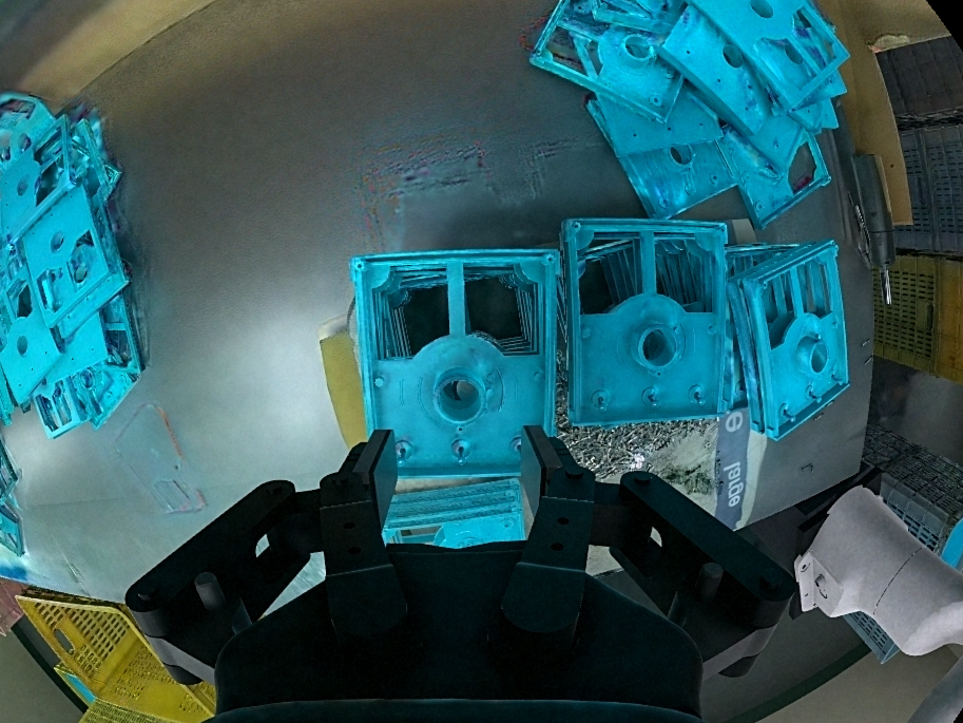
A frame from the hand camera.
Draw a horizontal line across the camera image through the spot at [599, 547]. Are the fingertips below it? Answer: no
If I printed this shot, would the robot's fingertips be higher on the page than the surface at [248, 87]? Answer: no
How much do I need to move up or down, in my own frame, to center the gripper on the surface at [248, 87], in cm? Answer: 24.3 cm up
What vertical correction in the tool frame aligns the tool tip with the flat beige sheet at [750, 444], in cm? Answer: 8.4 cm down
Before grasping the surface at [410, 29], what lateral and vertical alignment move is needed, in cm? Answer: 3.9 cm to the left, then 28.1 cm up
